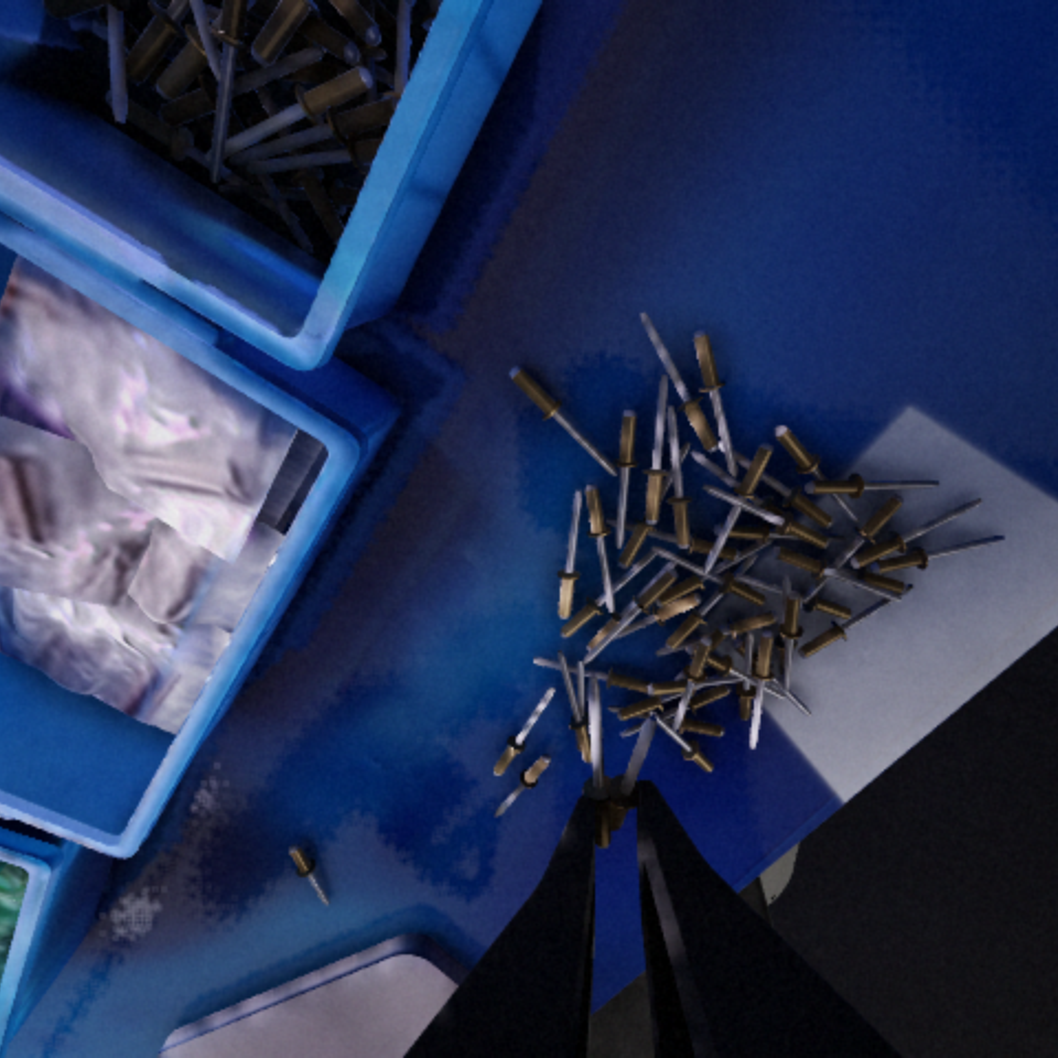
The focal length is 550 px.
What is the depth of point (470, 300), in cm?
14.5
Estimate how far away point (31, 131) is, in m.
0.102
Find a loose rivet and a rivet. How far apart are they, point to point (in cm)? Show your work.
Loose rivet: pixel (627, 435), depth ≈ 15.3 cm
Rivet: pixel (274, 45), depth ≈ 10.9 cm
Gap across the image ≈ 10.0 cm
Depth gap = 15.3 − 10.9 = 4.4 cm
Total distance = √(gap across the image² + depth gap²) = √(10.0² + 4.4²) = 10.9 cm
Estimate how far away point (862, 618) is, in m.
0.178
